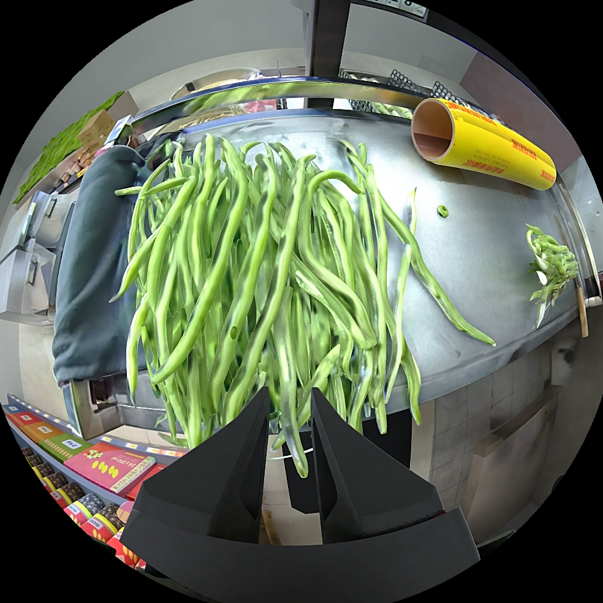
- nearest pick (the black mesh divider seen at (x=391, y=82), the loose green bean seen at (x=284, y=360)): the loose green bean
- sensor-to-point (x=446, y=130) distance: 199 millimeters
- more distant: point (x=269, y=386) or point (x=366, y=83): point (x=366, y=83)
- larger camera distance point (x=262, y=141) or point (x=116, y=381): point (x=262, y=141)
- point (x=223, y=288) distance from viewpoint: 137 millimeters
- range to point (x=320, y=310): 155 millimeters
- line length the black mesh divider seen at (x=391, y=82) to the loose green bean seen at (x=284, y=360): 1289 millimeters
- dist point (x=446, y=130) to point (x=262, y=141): 266 millimeters
